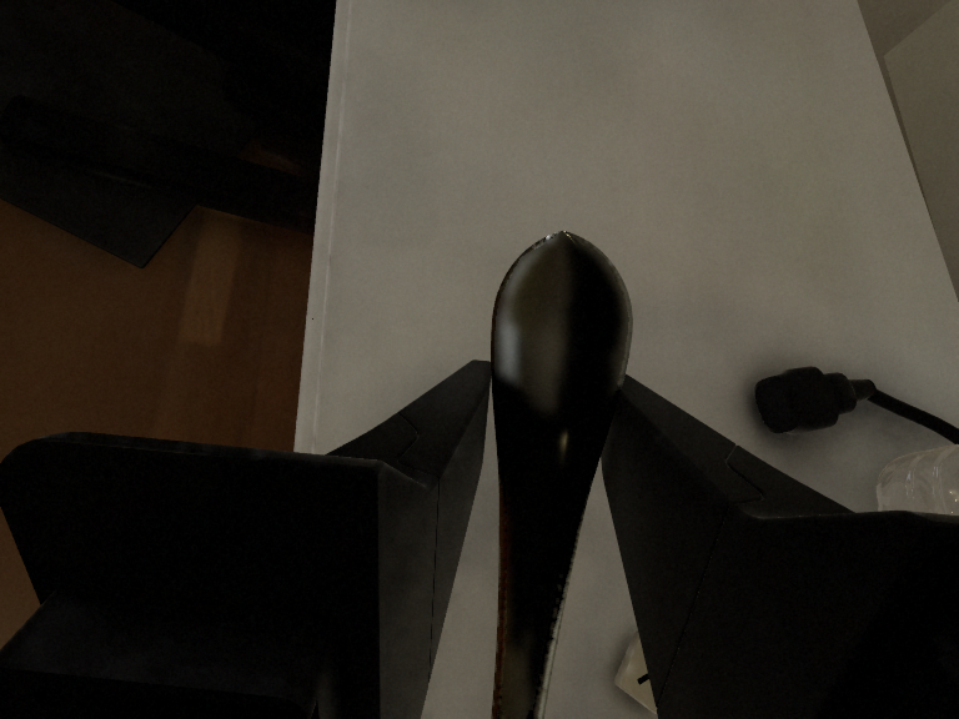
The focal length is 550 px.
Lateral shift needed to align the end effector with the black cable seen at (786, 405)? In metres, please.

0.110m right

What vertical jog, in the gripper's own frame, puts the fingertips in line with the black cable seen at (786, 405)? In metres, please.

0.061m down

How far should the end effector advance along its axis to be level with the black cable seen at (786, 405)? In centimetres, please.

roughly 10.4cm

